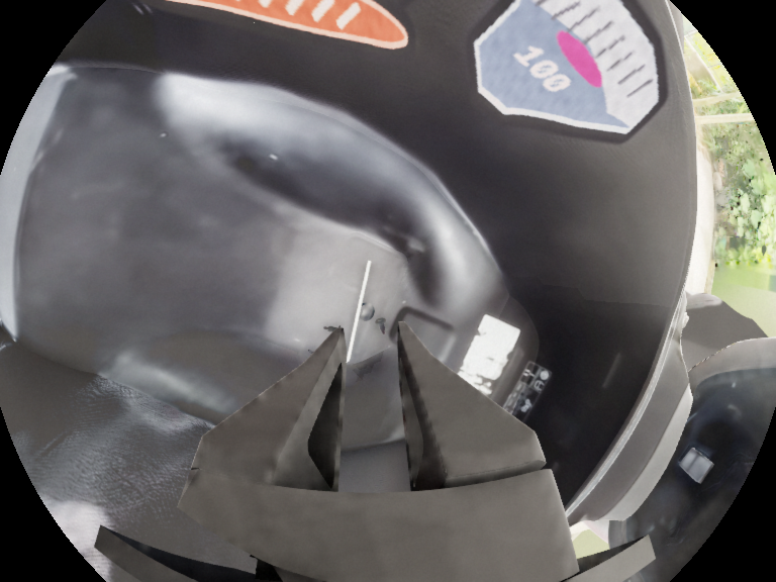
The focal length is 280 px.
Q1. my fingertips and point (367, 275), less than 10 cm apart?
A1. no

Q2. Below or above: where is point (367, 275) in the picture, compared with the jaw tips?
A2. above

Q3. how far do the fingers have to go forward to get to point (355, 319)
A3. roughly 5.3 in

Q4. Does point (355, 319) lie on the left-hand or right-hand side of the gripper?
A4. left

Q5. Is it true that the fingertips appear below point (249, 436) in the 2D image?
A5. no

